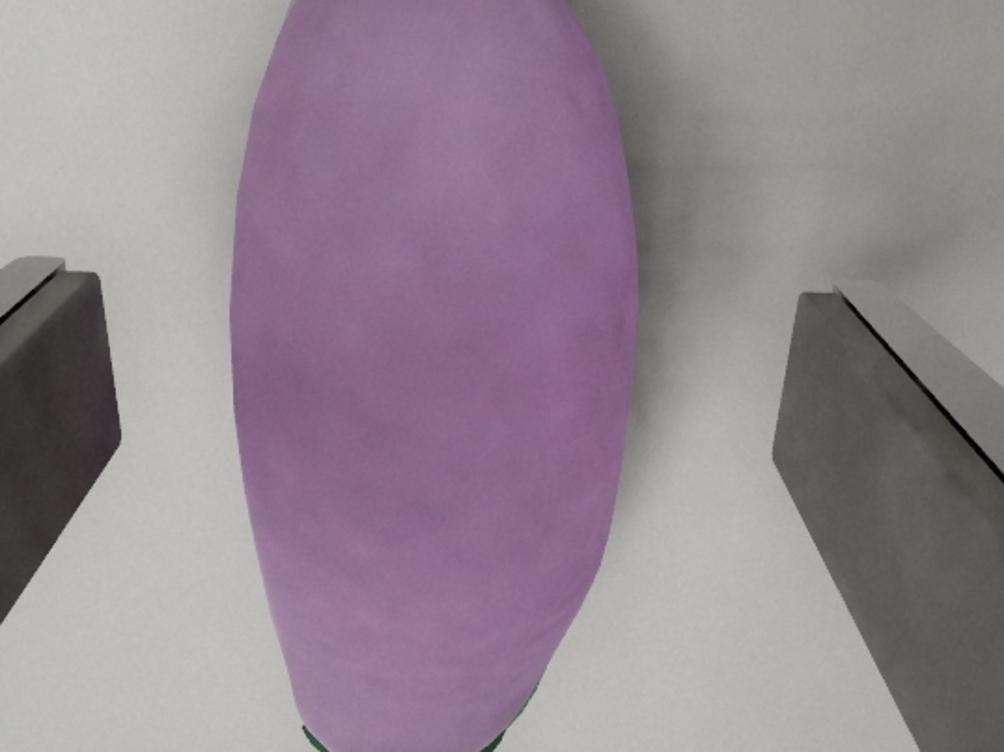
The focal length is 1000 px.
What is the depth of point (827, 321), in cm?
8.2
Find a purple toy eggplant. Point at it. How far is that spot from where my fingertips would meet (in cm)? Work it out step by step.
Where the fingertips would meet: at (450, 367), depth ≈ 9.2 cm
Purple toy eggplant: at (445, 228), depth ≈ 7.4 cm
Forward = object depth - fingertip depth = 7.4 - 9.2 = -1.8 cm
Right of the fingertips ≈ 0.0 cm
Down from the fingertips ≈ -1.1 cm
Distance = sqrt(forward^2 + right^2 + down^2) = sqrt((-1.8)^2 + 0.0^2 + (-1.1)^2) = 2.1 cm
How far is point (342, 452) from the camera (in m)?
0.079
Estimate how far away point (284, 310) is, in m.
0.077
